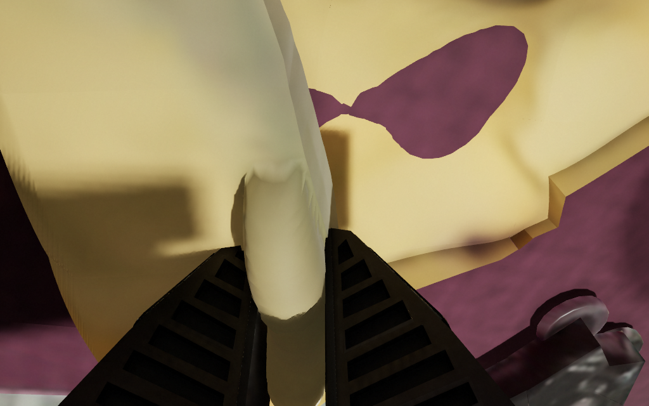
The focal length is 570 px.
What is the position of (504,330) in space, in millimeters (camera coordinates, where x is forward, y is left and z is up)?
(177, -55, -39)

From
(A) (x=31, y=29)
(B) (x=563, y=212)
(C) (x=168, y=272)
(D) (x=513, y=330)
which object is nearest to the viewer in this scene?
(A) (x=31, y=29)

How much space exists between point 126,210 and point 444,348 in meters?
0.047

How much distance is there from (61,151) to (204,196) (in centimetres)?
1.9

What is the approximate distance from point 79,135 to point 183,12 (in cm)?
2.1

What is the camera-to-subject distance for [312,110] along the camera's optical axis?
0.085m

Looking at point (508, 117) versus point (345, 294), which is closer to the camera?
point (345, 294)

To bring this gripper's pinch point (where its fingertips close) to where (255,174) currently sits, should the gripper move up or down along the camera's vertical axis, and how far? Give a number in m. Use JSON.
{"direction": "up", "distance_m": 0.019}

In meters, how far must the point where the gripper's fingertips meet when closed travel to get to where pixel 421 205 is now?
0.045

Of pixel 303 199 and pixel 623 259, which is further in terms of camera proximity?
pixel 623 259

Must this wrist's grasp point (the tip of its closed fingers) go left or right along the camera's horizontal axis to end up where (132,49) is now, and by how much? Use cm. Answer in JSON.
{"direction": "left", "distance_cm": 1.7}

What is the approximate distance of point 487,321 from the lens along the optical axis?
0.564 feet

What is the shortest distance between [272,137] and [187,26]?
0.017 metres

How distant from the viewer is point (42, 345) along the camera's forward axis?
0.138 metres

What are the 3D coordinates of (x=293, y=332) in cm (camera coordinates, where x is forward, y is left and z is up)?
(8.6, 0.5, -1.9)

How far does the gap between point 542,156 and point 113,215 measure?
9.2 centimetres

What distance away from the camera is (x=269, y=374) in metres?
0.092

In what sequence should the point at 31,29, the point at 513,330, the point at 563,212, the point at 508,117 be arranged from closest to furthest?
1. the point at 31,29
2. the point at 508,117
3. the point at 563,212
4. the point at 513,330

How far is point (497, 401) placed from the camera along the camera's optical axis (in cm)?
7.0

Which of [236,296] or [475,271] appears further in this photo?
[475,271]

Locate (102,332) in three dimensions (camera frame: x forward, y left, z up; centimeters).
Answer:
(9.8, 3.8, -2.2)

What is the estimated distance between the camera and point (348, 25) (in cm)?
9.7

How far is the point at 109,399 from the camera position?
7.2cm

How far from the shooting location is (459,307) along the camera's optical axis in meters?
0.164

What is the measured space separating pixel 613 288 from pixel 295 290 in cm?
13.4

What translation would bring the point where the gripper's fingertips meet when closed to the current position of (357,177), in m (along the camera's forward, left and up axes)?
(0.023, -0.012, 0.021)

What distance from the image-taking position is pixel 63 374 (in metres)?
0.147
